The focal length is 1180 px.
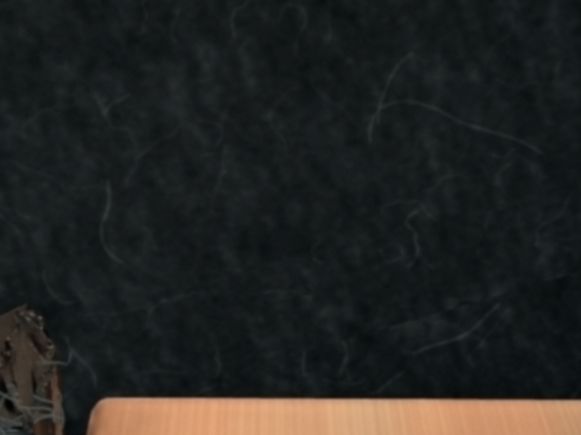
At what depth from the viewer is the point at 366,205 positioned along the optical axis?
0.416 feet

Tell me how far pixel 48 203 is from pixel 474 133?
0.150ft

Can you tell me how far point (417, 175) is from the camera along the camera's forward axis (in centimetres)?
12.5

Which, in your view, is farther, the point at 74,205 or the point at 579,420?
the point at 74,205

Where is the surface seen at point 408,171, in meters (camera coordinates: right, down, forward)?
(0.013, -0.005, 0.125)

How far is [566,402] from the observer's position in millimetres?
84

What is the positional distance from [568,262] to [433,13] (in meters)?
0.033

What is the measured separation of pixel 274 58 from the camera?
0.389 feet

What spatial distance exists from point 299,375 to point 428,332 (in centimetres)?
1.6

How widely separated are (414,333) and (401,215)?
0.050 ft

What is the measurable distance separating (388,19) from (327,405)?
0.157 ft

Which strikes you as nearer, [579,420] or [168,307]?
[579,420]

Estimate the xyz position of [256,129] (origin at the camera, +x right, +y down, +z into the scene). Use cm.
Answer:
(-0.4, -0.9, 12.2)

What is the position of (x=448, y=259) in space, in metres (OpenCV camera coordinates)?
(0.017, 0.005, 0.130)

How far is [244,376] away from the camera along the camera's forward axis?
0.448 feet

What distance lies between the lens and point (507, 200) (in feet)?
0.417

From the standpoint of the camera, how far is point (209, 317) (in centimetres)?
13.3

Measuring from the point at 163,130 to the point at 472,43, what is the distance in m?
0.033

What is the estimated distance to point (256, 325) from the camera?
133 millimetres

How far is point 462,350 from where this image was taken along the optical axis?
0.136 meters
